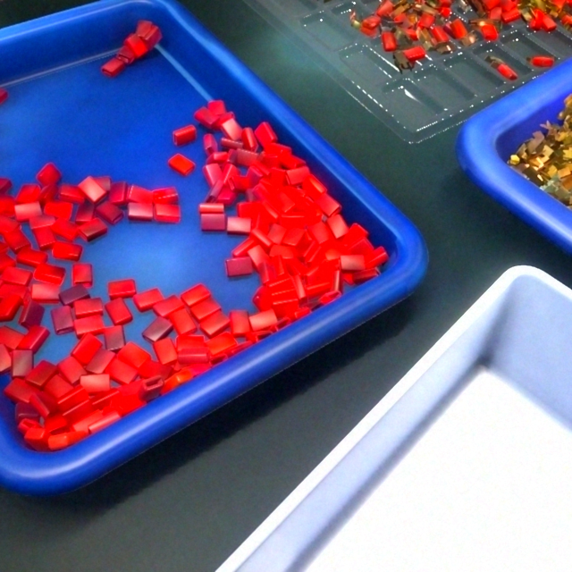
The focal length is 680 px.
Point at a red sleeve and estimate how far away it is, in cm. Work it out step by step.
Pixel: (189, 131)
Edges: (173, 140), (195, 131)
Span in the image = √((195 − 173)² + (140 − 131)²) = 24 px
Actual span ≈ 1.2 cm
Depth = focal length × actual span ÷ span in the image = 680 × 1.2 ÷ 24 = 34.0 cm
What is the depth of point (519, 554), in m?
0.240
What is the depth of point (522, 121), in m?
0.339
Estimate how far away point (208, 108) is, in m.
0.359
